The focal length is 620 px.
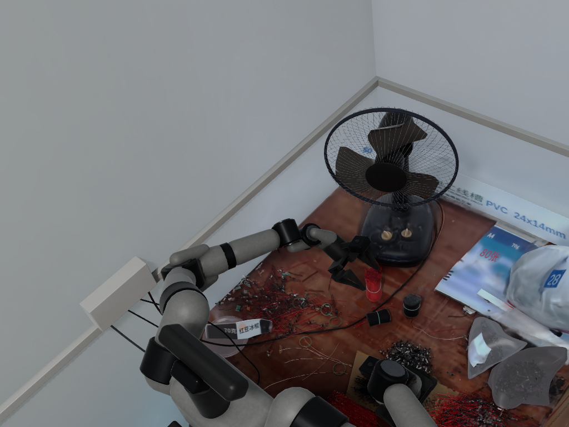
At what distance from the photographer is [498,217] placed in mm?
1850

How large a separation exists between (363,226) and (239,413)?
3.169 ft

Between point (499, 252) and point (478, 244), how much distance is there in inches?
2.54

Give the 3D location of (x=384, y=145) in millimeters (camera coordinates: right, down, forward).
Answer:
(252, -171, 1557)

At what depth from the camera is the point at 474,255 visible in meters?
1.785

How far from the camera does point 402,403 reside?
1060 mm

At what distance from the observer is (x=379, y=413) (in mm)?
1276

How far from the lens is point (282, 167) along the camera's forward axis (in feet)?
5.730

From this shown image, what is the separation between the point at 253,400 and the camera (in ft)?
3.418

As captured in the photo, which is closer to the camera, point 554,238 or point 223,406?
point 223,406

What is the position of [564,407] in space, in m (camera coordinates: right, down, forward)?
(0.550, 0.381, 1.209)

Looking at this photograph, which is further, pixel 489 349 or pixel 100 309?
pixel 489 349

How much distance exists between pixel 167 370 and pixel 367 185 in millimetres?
787

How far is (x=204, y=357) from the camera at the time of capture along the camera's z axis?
95.0cm

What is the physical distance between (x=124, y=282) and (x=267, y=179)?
502 millimetres

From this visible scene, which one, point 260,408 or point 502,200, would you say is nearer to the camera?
point 260,408

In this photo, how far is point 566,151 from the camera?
1.606m
